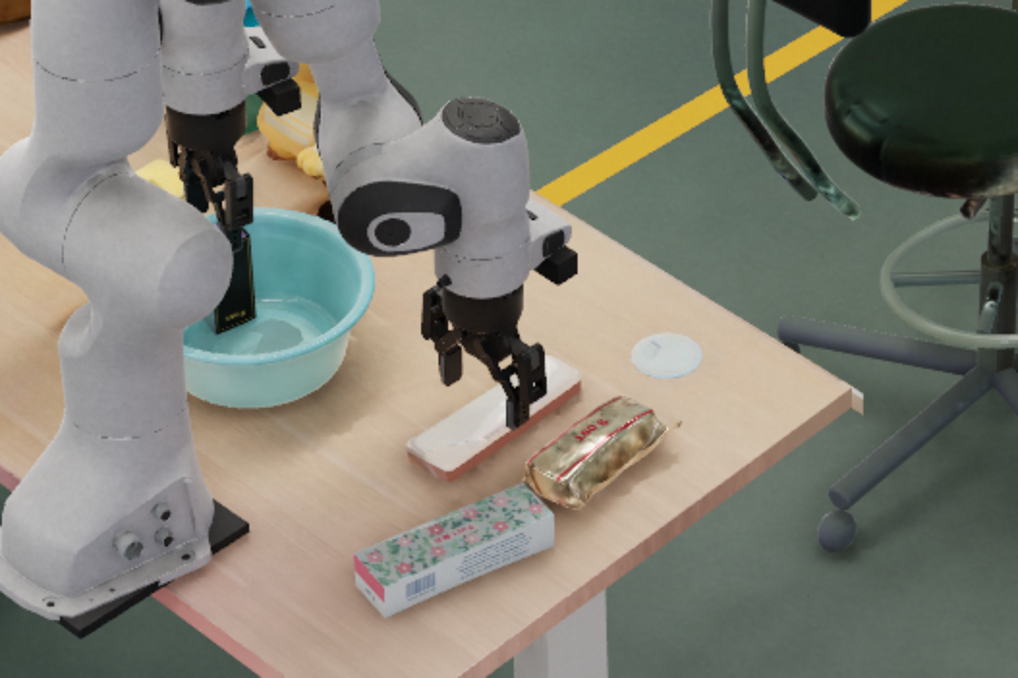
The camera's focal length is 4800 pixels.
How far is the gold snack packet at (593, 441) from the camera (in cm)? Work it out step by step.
Actual size: about 6.3 cm
Endpoints: (577, 421), (619, 473)
Size in the image = sqrt((619 - 577)^2 + (473 - 421)^2) = 67 px
Depth = focal length * actual size / size in the image = 4800 * 6.3 / 67 = 451.3 cm
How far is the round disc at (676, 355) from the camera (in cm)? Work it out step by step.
Actual size: about 6.8 cm
Endpoints: (631, 355), (703, 355)
Size in the image = 703 - 631 = 72 px
Depth = focal length * actual size / size in the image = 4800 * 6.8 / 72 = 453.3 cm
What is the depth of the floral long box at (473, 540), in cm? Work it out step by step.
Actual size: about 18.7 cm
Endpoints: (359, 590), (548, 509)
Size in the image = sqrt((548 - 359)^2 + (590 - 509)^2) = 206 px
Depth = focal length * actual size / size in the image = 4800 * 18.7 / 206 = 435.7 cm
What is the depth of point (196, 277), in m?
4.12
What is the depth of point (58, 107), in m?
4.07
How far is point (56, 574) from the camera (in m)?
4.31
